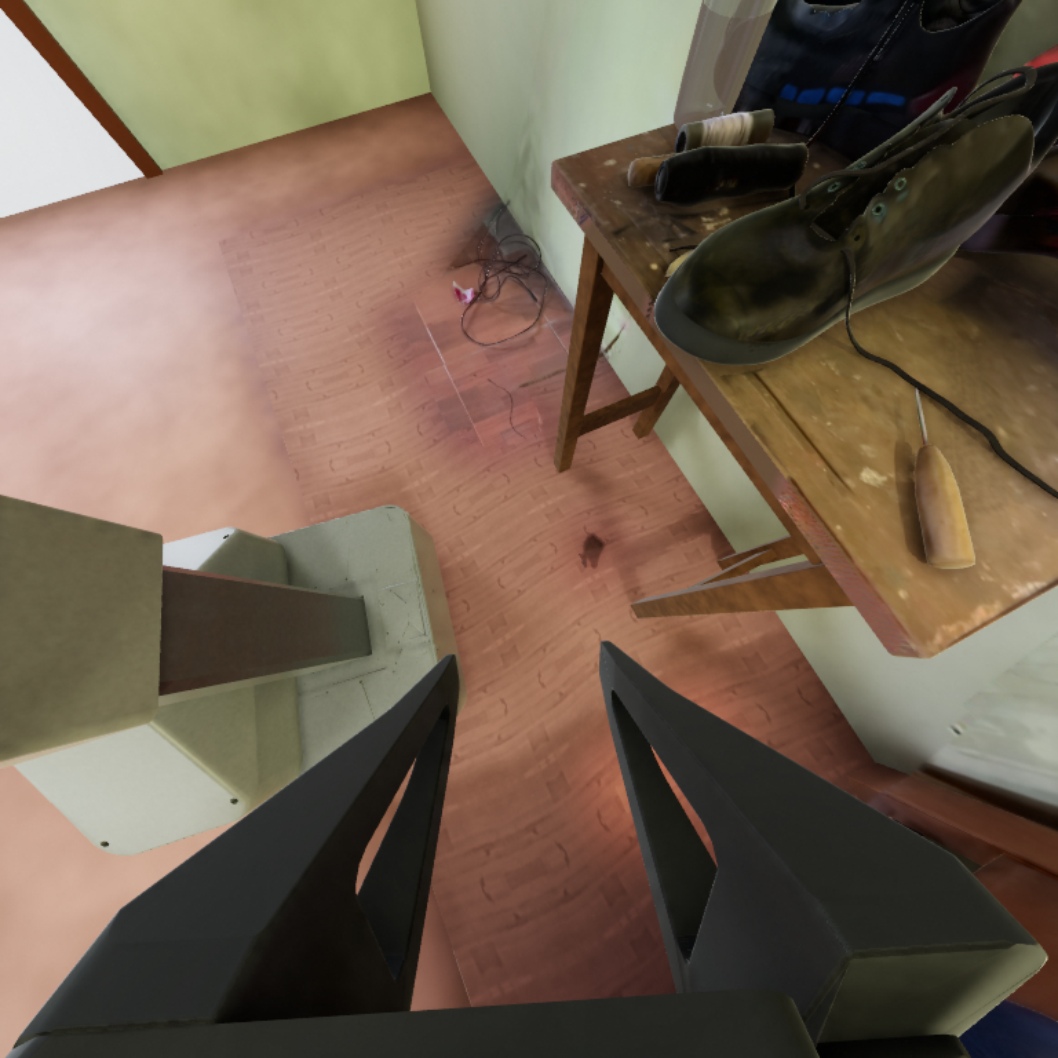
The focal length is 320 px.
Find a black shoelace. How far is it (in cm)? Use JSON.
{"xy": [965, 416], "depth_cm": 25.7}
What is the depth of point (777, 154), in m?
0.313
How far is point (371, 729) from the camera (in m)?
0.066
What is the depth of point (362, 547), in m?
0.707
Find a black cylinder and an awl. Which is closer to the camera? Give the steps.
Black cylinder: at (729, 178), depth ≈ 31.4 cm
Awl: at (941, 528), depth ≈ 22.2 cm
Compare the depths: 22.2 < 31.4
Closer: awl
